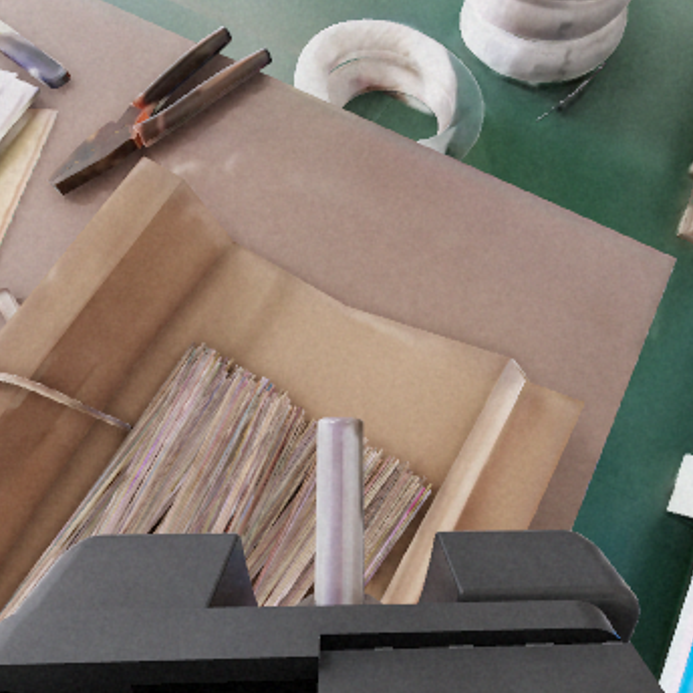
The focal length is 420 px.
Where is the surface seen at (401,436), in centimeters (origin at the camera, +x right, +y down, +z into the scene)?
(3.5, 5.8, 25.3)

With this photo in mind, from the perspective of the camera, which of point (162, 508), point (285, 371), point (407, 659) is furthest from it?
point (285, 371)

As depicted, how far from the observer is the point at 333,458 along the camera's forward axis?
0.439 feet

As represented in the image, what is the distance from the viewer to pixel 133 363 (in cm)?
27.2

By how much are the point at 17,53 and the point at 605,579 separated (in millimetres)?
517

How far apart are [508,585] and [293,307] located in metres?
0.259

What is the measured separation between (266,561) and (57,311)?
6.69 inches

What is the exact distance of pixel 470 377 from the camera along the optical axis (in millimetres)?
268

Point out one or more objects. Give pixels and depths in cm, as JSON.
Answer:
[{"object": "pliers", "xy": [111, 144], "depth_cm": 33.5}]

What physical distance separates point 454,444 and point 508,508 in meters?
0.076

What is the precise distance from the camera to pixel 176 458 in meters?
0.234

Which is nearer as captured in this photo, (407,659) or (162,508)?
(407,659)

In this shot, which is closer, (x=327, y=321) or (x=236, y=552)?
(x=236, y=552)

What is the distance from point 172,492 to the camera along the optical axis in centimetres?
23.7

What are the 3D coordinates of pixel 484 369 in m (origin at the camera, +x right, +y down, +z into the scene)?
(0.092, 0.018, 0.270)

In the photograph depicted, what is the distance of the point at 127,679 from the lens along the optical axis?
0.033 metres

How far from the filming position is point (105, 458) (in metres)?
0.250

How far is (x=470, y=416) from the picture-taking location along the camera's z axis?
25.8 cm
